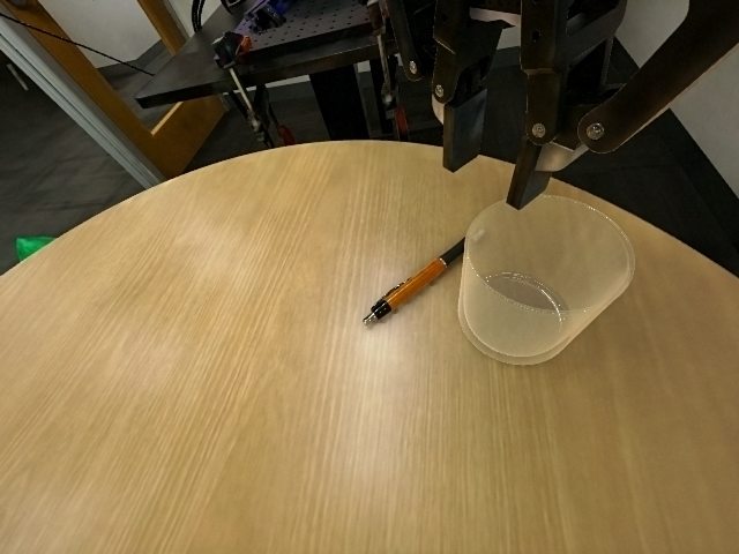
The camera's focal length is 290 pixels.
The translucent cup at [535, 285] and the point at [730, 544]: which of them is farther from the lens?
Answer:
translucent cup at [535, 285]
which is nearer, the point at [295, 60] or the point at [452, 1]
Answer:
point at [452, 1]
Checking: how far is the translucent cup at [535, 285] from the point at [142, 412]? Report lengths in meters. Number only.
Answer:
0.347
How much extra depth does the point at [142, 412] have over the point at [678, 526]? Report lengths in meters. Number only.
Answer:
0.096
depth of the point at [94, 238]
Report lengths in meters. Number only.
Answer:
0.407
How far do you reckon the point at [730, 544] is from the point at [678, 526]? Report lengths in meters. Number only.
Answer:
0.021
